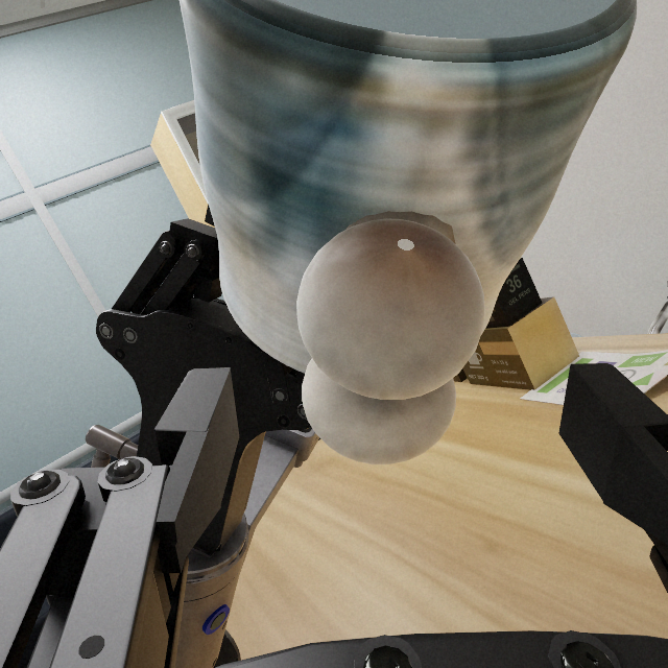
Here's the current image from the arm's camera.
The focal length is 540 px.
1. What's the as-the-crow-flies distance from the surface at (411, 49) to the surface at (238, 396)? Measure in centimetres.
13.5
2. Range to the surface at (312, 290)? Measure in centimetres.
9.1
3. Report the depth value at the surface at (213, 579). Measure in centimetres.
21.4
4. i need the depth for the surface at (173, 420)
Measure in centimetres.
8.1
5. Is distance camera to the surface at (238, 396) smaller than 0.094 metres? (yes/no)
No.
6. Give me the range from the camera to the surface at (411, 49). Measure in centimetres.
7.9
